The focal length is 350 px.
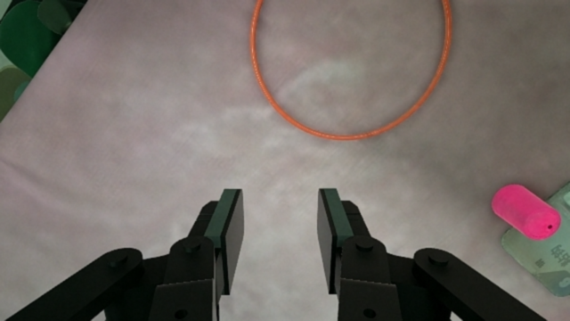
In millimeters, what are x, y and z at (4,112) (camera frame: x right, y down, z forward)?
(-697, -118, 857)

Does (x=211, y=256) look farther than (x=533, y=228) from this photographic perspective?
No

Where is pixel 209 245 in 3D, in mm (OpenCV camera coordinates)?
(-21, 24, 97)

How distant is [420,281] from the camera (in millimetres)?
89

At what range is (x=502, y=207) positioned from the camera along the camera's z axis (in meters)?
0.28

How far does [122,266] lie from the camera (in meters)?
0.09

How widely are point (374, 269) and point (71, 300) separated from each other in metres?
0.07

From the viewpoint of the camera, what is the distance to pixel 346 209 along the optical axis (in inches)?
5.01

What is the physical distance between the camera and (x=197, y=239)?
0.10 meters

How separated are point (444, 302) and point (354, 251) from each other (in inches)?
0.96

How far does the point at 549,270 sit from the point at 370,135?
0.712 feet

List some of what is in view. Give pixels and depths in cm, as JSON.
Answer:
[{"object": "pink cylinder", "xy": [535, 226], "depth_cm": 25.9}, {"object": "orange ring", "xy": [254, 61], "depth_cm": 25.2}]

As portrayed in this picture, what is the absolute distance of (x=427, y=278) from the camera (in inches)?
3.40

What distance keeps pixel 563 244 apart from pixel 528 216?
9.0 centimetres

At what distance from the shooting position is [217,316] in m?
0.10

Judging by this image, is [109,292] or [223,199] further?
[223,199]

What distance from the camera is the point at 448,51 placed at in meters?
0.25

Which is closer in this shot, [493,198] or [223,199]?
[223,199]
